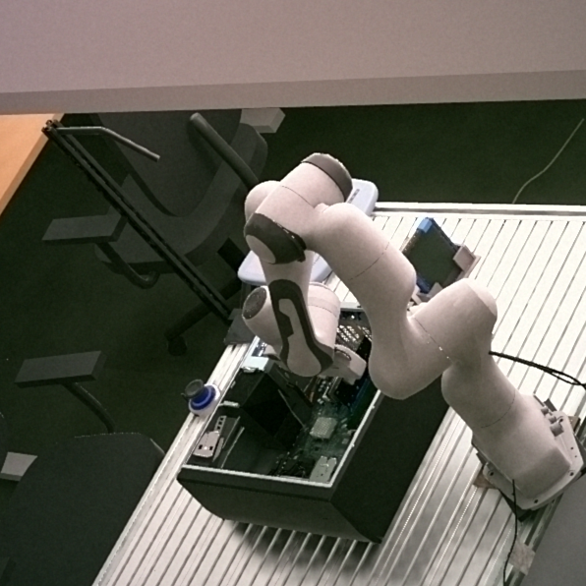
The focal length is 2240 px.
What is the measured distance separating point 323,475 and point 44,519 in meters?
1.400

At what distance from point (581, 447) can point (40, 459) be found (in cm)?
197.7

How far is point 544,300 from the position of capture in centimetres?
434.5

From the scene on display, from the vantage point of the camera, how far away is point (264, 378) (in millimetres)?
4414

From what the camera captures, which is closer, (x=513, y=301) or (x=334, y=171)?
(x=334, y=171)

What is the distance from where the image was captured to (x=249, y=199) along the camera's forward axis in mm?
3946

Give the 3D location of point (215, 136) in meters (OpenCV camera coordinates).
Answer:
(-0.197, -0.400, 5.706)

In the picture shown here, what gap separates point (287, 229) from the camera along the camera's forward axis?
12.486ft

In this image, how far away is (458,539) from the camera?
4.069m

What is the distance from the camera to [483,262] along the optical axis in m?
4.521

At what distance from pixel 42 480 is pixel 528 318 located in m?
1.674

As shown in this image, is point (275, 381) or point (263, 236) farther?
point (275, 381)

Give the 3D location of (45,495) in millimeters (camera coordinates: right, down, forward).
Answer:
(-608, 497, 5503)

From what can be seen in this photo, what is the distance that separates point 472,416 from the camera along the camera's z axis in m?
3.959

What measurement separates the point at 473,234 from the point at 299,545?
29.87 inches

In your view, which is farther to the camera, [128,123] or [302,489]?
[128,123]

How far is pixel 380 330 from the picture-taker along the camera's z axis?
384.3cm
